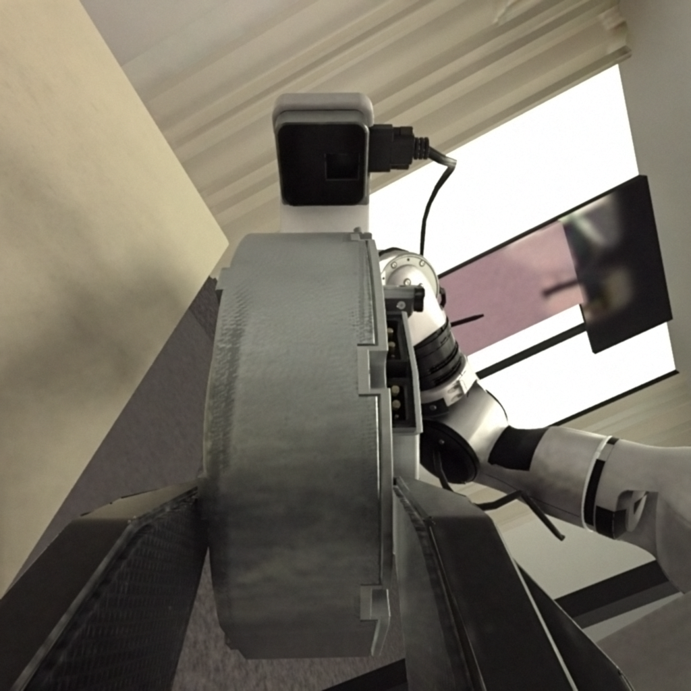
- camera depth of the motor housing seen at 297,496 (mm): 66
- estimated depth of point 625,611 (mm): 763
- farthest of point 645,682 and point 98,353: point 98,353
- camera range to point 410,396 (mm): 87
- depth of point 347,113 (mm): 202
